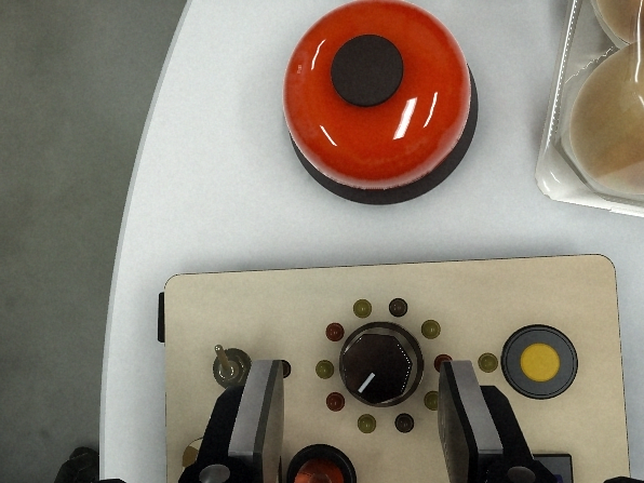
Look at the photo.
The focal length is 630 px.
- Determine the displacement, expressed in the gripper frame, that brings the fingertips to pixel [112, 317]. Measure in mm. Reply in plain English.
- The fingertips will meet pixel [112, 317] after a gripper-frame move of 97 mm left, 26 mm down and 90 mm forward.
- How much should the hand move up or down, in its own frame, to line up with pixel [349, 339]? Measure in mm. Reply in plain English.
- The up/down move of the end effector in its own frame that lines it up with pixel [349, 339] is 10 mm down.
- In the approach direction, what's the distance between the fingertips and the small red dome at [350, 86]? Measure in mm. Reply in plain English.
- The axial distance from the jaws to the small red dome at [350, 86] is 67 mm.
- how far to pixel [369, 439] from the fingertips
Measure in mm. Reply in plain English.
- Distance from the claw tips to pixel [369, 439] is estimated at 53 mm.
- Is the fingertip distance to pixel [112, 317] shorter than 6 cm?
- No
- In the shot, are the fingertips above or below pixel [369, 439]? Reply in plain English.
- In the shot, the fingertips are above pixel [369, 439].
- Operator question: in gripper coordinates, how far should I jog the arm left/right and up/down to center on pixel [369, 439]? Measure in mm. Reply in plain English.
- Aligning the claw with pixel [369, 439] in the gripper frame takes 3 mm right and 41 mm down.
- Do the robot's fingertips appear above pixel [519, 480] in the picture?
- Yes.
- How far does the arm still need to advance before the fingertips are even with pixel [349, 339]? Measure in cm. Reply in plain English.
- Pixel [349, 339] lies ahead of the gripper tips, along the gripper axis, by 4.2 cm.
